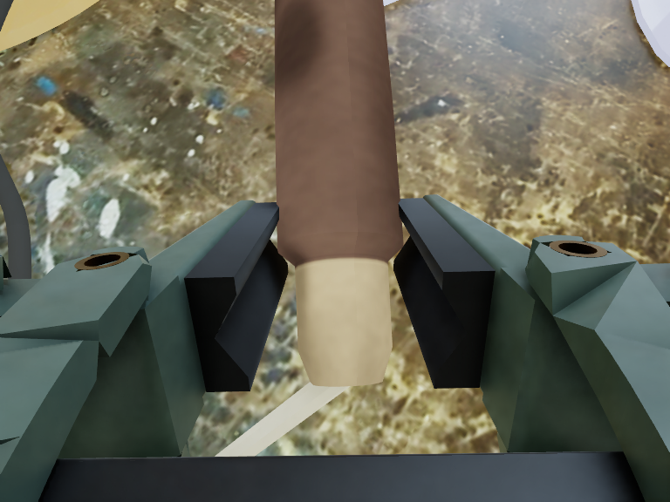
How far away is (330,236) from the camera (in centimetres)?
8.3

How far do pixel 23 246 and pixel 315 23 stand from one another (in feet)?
0.615

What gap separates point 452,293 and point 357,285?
3.3 centimetres

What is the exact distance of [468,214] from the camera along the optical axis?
0.078 meters

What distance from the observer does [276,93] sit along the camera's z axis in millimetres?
104

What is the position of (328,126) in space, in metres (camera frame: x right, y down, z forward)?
(-0.002, -0.030, 0.089)

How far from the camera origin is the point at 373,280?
8.7 cm

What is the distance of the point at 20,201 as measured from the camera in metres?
0.195

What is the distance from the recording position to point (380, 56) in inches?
3.96

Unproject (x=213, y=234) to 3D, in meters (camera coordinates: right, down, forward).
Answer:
(-0.024, -0.003, 0.071)

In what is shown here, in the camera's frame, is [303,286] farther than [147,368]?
Yes

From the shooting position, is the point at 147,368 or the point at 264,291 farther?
the point at 264,291

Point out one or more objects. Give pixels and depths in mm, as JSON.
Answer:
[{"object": "brown cylinder", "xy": [349, 152], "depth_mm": 87}]

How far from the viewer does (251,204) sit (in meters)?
0.097

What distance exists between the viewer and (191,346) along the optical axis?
5.6 cm

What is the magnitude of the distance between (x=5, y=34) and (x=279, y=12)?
227 millimetres

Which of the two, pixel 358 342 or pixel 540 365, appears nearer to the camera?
pixel 540 365
